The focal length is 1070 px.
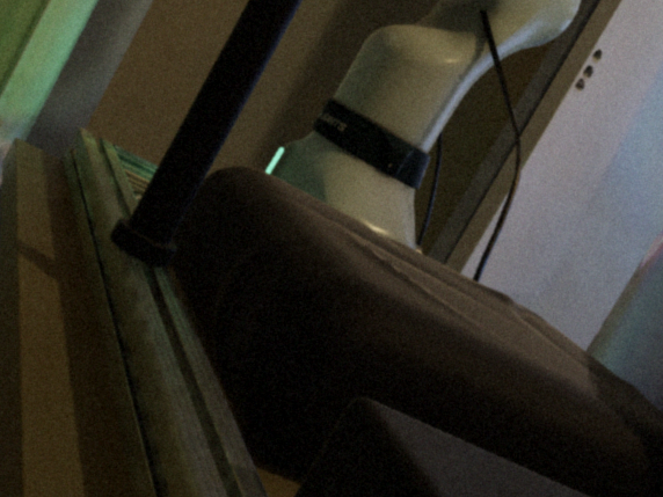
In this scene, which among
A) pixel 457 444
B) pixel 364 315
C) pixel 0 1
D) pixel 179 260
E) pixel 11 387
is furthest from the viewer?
pixel 0 1

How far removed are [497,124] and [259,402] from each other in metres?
2.568

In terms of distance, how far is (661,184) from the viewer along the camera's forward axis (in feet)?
6.765

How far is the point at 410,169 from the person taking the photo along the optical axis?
1026 millimetres

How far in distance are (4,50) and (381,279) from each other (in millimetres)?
571

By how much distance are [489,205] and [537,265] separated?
8.40 inches

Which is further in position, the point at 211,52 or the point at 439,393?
the point at 211,52

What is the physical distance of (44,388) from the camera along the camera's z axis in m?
0.513

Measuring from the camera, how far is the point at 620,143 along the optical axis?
1.889m

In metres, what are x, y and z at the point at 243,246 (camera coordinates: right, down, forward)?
(-0.054, -0.001, 0.663)

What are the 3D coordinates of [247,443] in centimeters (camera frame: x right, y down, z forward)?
(-4.6, 10.7, 59.1)

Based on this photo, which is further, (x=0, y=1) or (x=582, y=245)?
(x=582, y=245)

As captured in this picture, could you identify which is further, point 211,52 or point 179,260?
point 211,52

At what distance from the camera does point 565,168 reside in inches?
71.27

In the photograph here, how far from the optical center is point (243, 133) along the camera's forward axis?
8.028 ft

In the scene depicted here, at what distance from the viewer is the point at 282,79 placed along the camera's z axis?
2.445 meters

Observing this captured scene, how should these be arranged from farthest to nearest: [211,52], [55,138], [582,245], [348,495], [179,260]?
1. [211,52]
2. [582,245]
3. [55,138]
4. [179,260]
5. [348,495]

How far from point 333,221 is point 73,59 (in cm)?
72.7

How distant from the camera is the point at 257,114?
244.6 cm

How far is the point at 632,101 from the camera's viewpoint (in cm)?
184.7

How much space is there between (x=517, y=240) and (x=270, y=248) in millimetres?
1237

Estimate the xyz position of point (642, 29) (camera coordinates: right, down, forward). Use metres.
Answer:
(0.514, -0.362, 1.761)

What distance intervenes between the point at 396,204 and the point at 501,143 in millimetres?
810
